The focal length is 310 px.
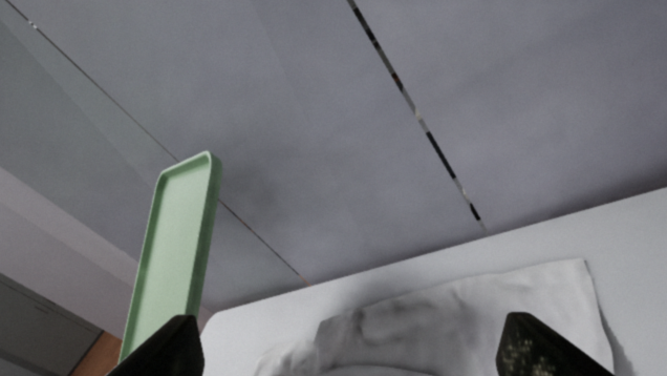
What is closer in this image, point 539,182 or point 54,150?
point 539,182

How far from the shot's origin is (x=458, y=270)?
0.50 metres

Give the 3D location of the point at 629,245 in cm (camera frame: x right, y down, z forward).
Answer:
(36.3, 7.0, 38.2)

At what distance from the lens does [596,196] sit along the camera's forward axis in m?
0.47

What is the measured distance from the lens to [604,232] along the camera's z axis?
0.41 meters

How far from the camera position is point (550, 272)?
16.03 inches

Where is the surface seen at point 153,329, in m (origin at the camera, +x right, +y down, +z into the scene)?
(-0.253, 0.199, 0.439)

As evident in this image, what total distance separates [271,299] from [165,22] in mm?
601

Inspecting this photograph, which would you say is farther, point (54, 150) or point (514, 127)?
point (54, 150)

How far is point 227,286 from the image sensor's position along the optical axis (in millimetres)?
825

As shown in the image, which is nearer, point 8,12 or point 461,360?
point 461,360

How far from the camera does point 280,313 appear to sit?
2.284ft

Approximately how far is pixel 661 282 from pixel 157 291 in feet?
2.07

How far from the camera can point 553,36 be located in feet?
1.16

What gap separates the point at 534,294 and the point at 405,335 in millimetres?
187

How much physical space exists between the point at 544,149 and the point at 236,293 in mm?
766

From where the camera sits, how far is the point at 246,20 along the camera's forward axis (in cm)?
38.7
